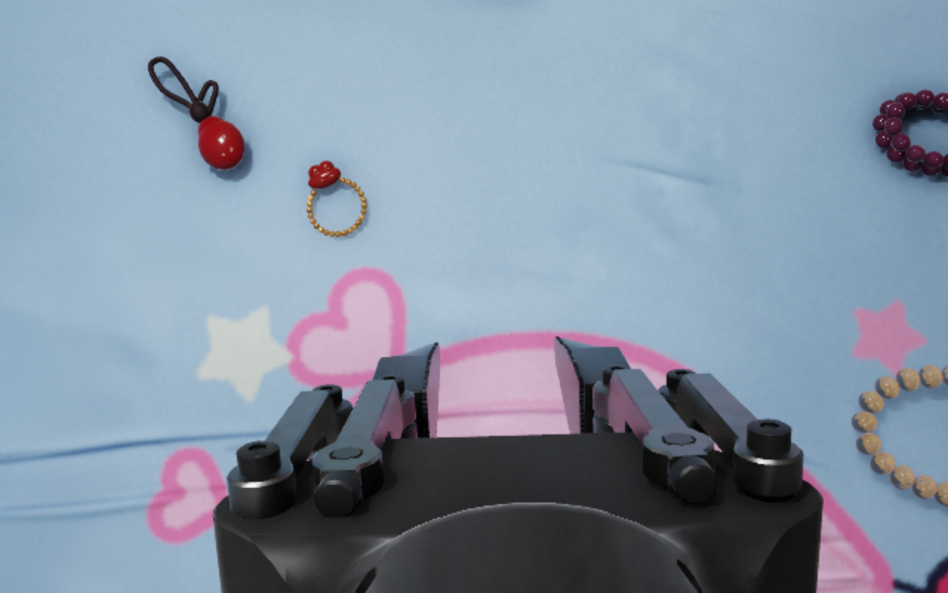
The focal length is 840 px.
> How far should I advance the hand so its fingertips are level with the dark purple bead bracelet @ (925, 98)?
3 in
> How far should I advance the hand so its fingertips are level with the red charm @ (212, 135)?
3 in
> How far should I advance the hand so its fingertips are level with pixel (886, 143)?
3 in
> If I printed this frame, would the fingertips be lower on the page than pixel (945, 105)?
Yes
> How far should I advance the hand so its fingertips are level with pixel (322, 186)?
3 in
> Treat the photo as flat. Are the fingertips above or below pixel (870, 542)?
Above
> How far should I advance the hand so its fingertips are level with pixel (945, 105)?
3 in
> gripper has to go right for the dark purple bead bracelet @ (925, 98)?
Yes
